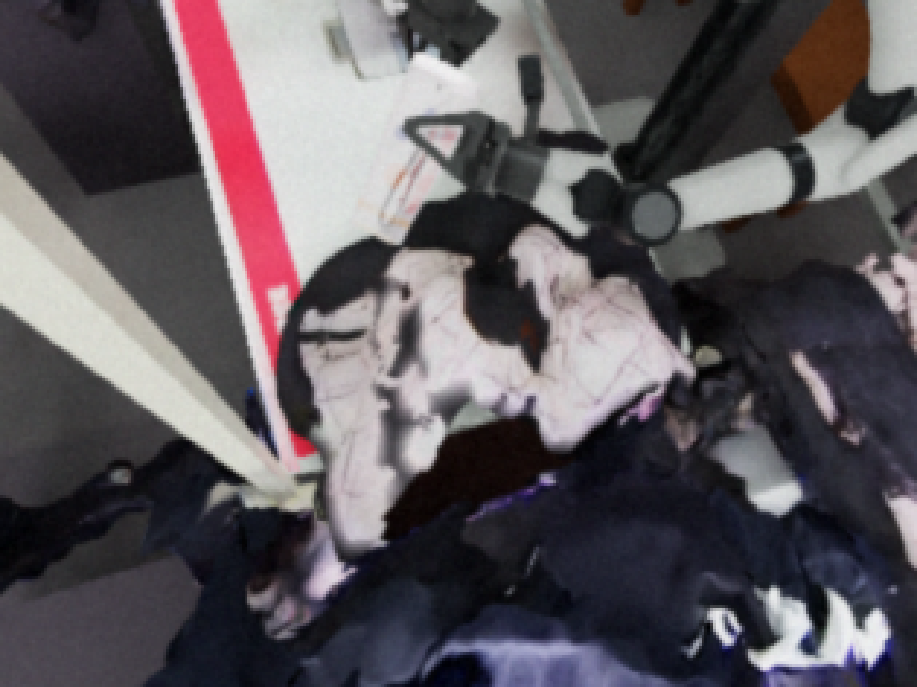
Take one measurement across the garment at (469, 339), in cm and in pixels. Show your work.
True size ≈ 49.7 cm
Edge pixels: (290, 427), (648, 253)
Apparent size = √((648 - 290)² + (427 - 253)²) = 398 px
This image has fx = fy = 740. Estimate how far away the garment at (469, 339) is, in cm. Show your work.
Depth = focal length · true size / apparent size = 740 · 49.7 / 398 = 92.4 cm
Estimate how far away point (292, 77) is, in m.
1.04
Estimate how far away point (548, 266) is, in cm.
84.6
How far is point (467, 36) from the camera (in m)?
0.78
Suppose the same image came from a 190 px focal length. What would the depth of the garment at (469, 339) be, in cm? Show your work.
Depth = focal length · true size / apparent size = 190 · 49.7 / 398 = 23.7 cm
